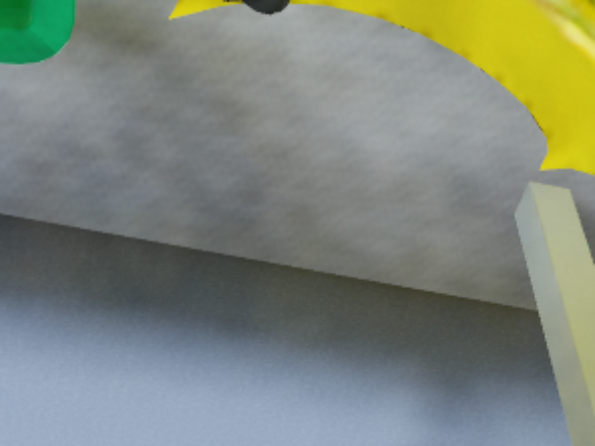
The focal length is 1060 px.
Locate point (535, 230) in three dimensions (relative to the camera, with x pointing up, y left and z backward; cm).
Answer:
(-0.6, -20.9, -92.7)

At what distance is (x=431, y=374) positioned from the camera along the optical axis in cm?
112.6

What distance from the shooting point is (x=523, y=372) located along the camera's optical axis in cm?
112.3

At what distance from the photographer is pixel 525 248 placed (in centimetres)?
94.3

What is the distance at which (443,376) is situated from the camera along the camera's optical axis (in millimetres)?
1128

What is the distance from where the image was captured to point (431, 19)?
0.553m

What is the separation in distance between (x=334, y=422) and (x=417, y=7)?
707 mm

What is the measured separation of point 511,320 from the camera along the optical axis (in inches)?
42.41

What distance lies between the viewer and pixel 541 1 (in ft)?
1.695

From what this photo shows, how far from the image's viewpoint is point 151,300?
41.91 inches

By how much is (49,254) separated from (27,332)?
0.369 ft

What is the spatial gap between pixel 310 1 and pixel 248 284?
0.527 meters

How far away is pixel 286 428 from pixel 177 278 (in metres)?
0.247

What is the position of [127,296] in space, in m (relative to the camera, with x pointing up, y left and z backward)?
(-0.074, 0.171, -1.062)

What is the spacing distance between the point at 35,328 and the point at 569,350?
558 mm

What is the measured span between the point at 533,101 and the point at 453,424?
0.708 m

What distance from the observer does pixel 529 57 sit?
52.7 centimetres

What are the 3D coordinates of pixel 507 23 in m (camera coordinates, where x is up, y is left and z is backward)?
(0.100, -0.105, -0.531)
